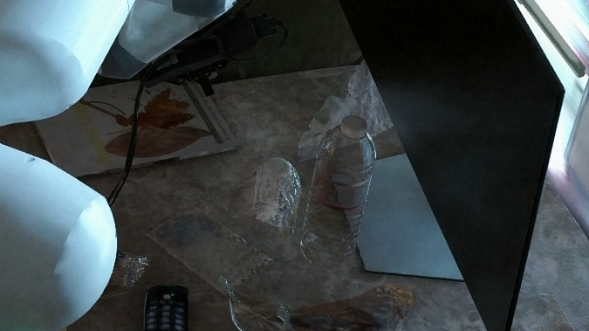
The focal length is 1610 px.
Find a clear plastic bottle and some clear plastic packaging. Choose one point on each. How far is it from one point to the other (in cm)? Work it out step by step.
Clear plastic bottle: at (339, 168), depth ~ 174.8 cm
Clear plastic packaging: at (262, 195), depth ~ 184.7 cm
Gap across the image ~ 9.3 cm
Depth gap = 184.7 - 174.8 = 9.9 cm
Straight-line distance = sqrt(gap across the image**2 + depth gap**2) = sqrt(9.3**2 + 9.9**2) = 13.6 cm
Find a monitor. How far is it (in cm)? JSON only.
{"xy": [505, 93], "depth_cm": 154.8}
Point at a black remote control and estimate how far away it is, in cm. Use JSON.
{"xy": [163, 316], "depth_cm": 171.0}
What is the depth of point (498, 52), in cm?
155.6
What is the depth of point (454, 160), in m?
1.710
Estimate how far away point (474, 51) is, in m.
1.621
